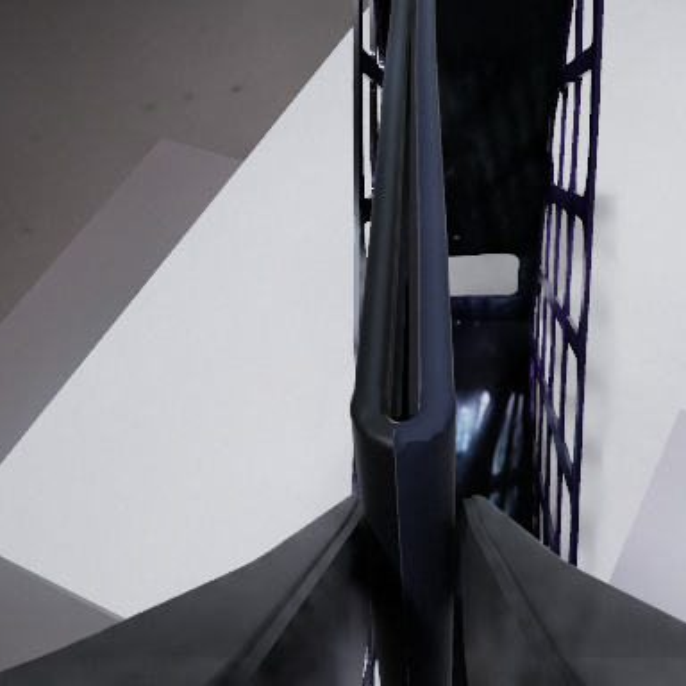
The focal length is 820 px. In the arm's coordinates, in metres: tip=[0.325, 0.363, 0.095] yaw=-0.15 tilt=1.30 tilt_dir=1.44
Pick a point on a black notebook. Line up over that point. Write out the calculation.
Black notebook: pixel (397, 299)
Spot straight below the gripper: (417, 551)
Error right in the image ≈ -0.001 m
Error up in the image ≈ 0.022 m
Image right, in the arm's axes = (cos(yaw), sin(yaw)) = (cos(-0.15), sin(-0.15)) = (0.989, -0.149)
Image up, in the arm's axes = (-sin(yaw), cos(yaw)) = (0.149, 0.989)
Move = error right × image right + error up × image up = -0.001 × (0.989, -0.149) + 0.022 × (0.149, 0.989) = (0.002, 0.022) m
Goal = tip + move = (0.325, 0.363) + (0.002, 0.022) = (0.327, 0.385) m
Distance to move = √(0.002² + 0.022²) = 0.022 m
Lined up to begin with (within 0.02 m)? 0.022 ≥ 0.02, so no
